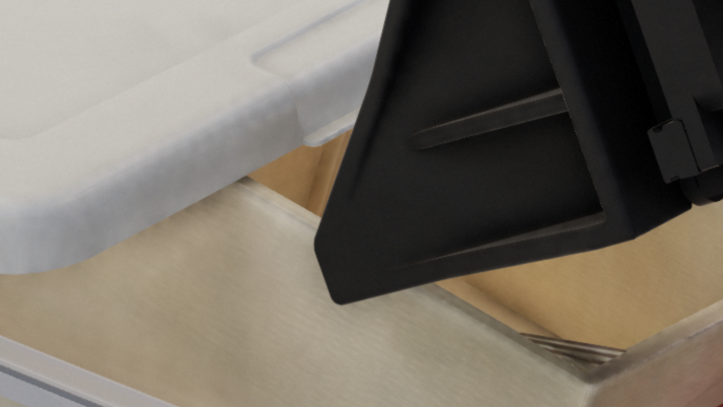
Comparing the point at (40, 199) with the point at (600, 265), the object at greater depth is the point at (600, 265).
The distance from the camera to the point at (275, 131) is 26.2 in.
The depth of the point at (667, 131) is 22.1 in.
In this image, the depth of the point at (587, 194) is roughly 23.3 in.
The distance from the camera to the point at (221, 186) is 25.9 in.
